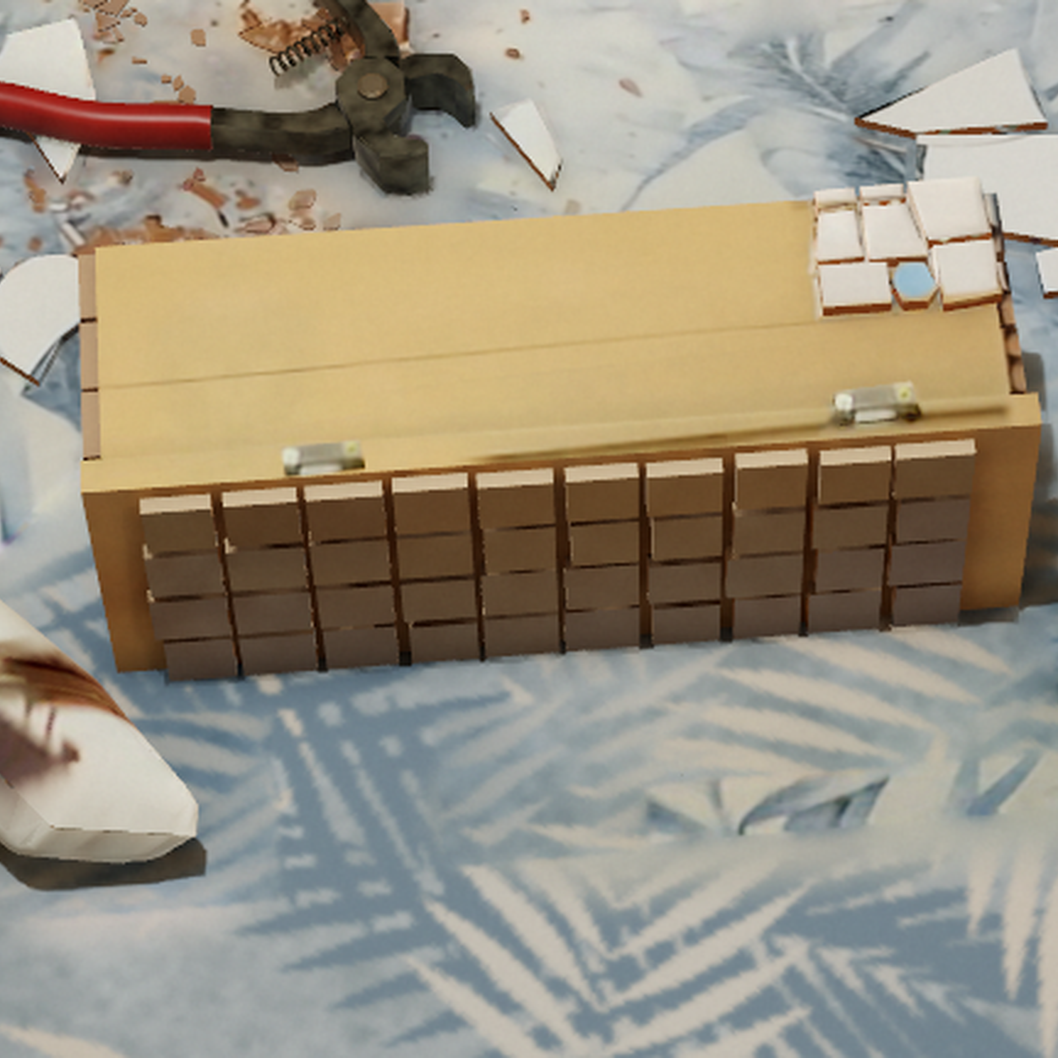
How long is the wooden box at (549, 373) from one end to the other?
(A) 0.5 m (B) 0.3 m
(B) 0.3 m
Tell me the distance between the red handled tile nippers at (361, 118) and the wooden box at (549, 373). Roughly is fine.
0.2 m
